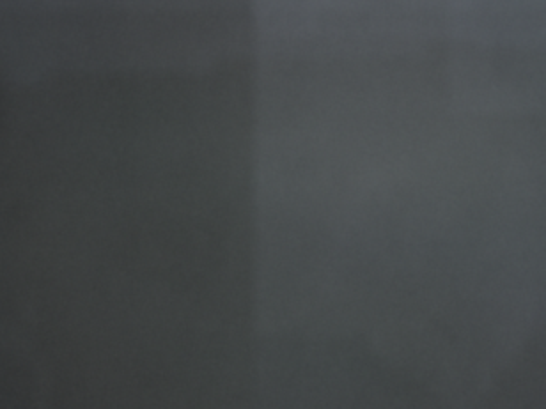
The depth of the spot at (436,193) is 5.5 cm.
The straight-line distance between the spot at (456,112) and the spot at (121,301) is 1.4 cm.
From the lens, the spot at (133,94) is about 5.3 cm away.
